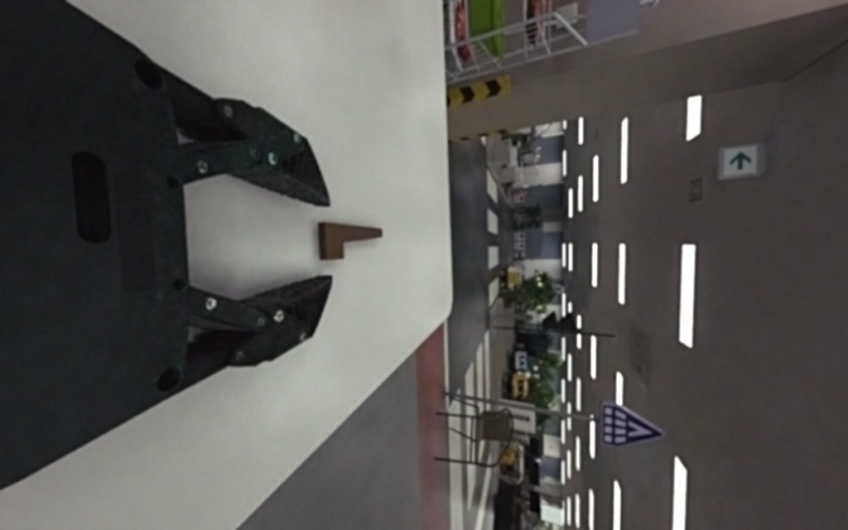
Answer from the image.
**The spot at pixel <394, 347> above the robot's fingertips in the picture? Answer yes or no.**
No.

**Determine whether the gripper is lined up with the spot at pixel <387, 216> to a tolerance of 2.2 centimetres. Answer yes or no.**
No.

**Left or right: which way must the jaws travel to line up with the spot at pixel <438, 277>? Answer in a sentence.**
To grasp the spot at pixel <438, 277>, the jaws have to slide right.

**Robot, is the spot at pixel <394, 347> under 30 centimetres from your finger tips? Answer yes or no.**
Yes.

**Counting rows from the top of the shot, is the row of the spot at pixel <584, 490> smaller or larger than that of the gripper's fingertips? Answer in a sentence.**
The row number is larger for the spot at pixel <584, 490>.

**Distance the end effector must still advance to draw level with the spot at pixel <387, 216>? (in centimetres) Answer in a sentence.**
The remaining forward travel before the fingers are even with the spot at pixel <387, 216> is 9.9 centimetres.

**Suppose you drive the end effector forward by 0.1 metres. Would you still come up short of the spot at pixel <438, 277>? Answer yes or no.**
Yes.

